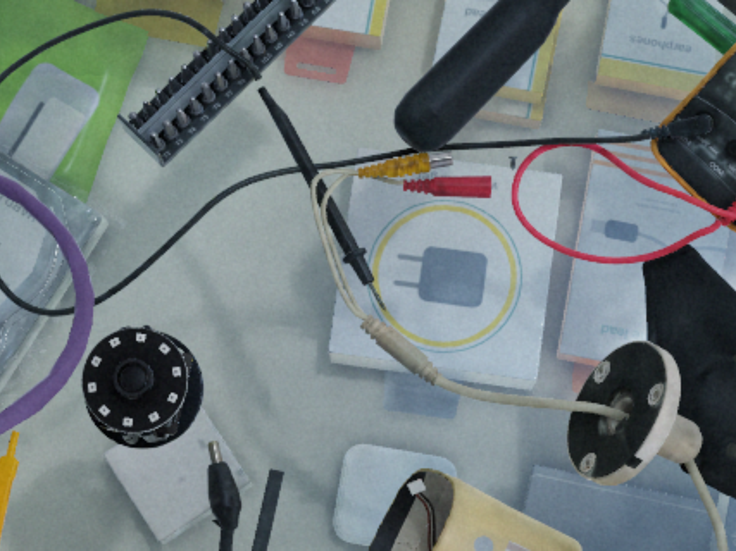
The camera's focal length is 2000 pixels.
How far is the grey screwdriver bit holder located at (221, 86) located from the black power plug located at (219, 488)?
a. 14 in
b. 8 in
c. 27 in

b.

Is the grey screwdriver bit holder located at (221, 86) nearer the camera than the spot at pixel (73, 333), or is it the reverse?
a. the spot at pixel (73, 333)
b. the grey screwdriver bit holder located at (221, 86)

a.

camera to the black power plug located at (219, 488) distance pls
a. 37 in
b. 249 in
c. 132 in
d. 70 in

a.

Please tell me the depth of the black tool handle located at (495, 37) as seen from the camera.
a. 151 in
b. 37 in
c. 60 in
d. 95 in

b.

